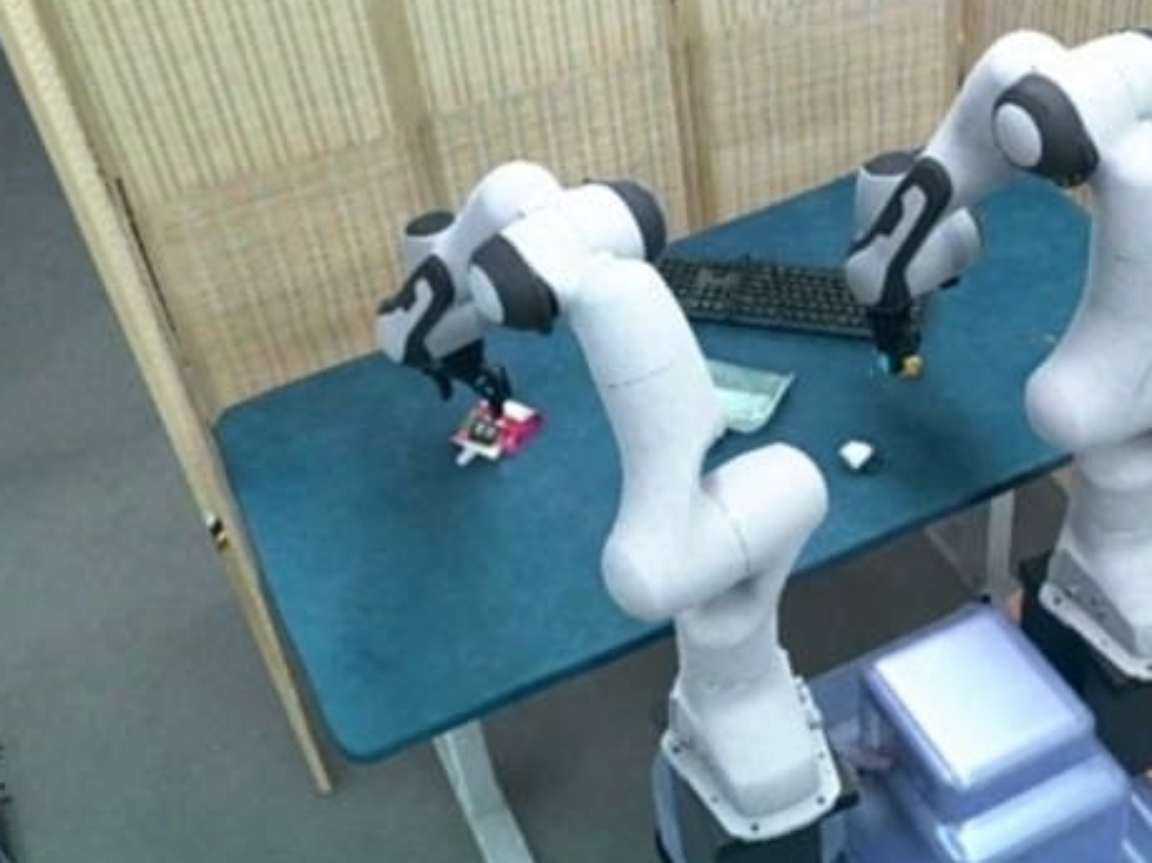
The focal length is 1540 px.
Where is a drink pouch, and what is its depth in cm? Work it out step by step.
Location: (486, 431)
Opposite edges: (472, 451), (519, 405)
Apparent size = √((519 - 472)² + (451 - 405)²) = 66 px
Real size ≈ 10.0 cm
Distance from the camera = focal length × real size / apparent size = 1540 × 10.0 / 66 = 233.3 cm
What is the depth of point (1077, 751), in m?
1.754
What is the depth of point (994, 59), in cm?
162.8
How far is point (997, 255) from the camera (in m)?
2.427
